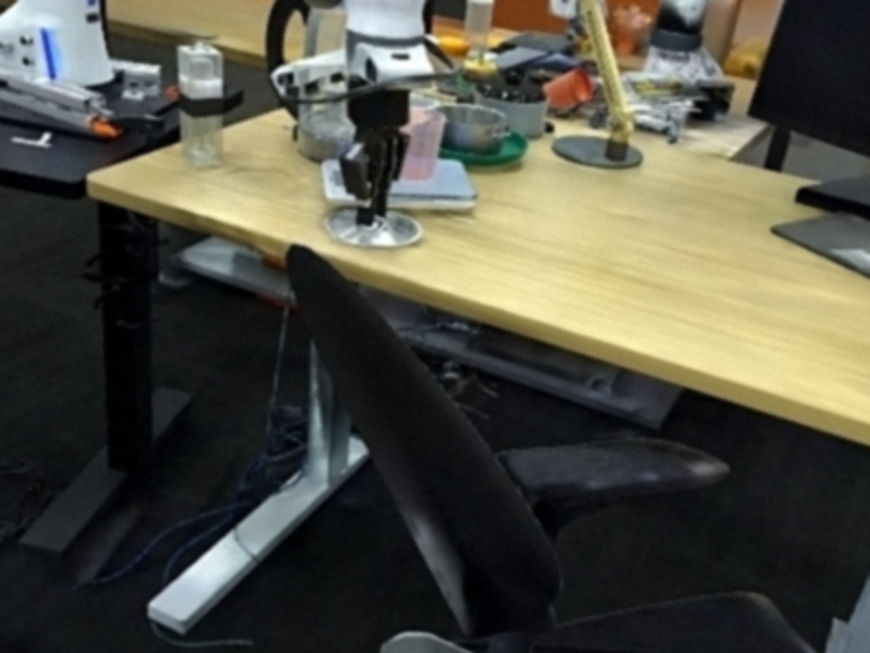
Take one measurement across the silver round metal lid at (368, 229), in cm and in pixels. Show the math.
Actual size ≈ 11.8 cm
Edges: (326, 229), (422, 229)
Size in the image = 422 − 326 = 96 px
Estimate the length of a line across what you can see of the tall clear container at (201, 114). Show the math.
Actual size ≈ 16.2 cm
Edges: (199, 42), (203, 166)
Size in the image = √((203 − 199)² + (166 − 42)²) = 124 px
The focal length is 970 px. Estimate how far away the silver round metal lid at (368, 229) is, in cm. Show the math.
Distance = focal length × actual size / size in the image = 970 × 11.8 / 96 = 119.2 cm
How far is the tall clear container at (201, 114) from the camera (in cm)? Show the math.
Distance = focal length × actual size / size in the image = 970 × 16.2 / 124 = 126.7 cm
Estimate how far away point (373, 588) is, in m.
1.794
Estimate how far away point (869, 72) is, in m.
1.246
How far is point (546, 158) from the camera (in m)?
1.539
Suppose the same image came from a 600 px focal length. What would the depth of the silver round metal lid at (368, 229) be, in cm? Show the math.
Distance = focal length × actual size / size in the image = 600 × 11.8 / 96 = 73.8 cm
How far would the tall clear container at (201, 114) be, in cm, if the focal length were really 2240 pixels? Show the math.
Distance = focal length × actual size / size in the image = 2240 × 16.2 / 124 = 292.6 cm
